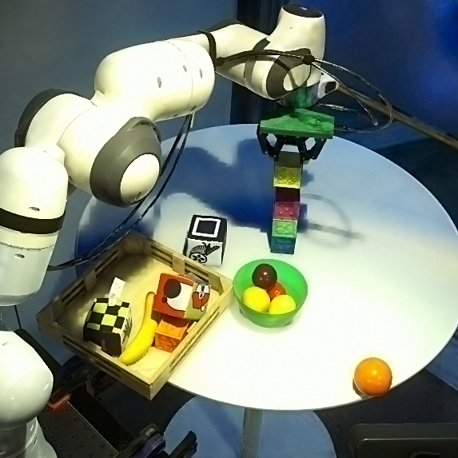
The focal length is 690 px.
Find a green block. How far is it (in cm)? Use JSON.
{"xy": [285, 229], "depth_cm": 154.0}
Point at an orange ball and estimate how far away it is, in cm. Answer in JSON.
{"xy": [368, 377], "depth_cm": 127.8}
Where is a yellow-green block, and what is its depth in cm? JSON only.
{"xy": [292, 178], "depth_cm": 140.3}
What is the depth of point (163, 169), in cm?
125.1
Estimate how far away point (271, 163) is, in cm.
183.5
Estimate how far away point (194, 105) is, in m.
0.987
